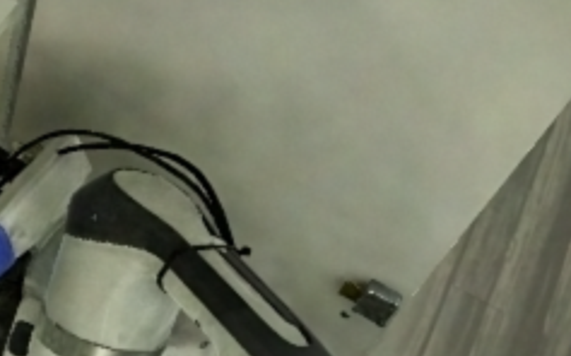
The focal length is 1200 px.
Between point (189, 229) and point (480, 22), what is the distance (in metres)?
0.24

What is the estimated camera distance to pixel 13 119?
111.2 centimetres

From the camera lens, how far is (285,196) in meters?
1.03

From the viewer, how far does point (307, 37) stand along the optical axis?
890mm

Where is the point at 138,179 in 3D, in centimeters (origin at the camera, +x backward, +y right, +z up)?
(-86.0, -10.5, -0.1)

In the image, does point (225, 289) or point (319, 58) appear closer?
point (225, 289)

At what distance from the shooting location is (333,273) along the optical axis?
42.65 inches

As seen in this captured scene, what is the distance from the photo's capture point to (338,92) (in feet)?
3.01

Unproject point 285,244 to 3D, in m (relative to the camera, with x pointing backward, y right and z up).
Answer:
(-1.081, 0.000, -0.059)

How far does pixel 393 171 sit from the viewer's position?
3.139 feet

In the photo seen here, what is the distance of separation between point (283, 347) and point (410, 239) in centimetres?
28.2

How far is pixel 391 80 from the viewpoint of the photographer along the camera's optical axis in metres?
0.89

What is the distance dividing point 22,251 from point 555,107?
0.42m

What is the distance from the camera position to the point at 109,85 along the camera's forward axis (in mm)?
1021

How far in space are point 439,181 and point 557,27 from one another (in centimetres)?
19.1

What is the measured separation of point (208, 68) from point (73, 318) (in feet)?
0.76

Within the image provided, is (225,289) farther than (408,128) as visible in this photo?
No

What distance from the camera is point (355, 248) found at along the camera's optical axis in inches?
41.19

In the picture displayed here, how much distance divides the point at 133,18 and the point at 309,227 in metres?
0.24

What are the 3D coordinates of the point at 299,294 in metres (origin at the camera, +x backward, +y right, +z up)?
(-1.128, 0.014, -0.109)
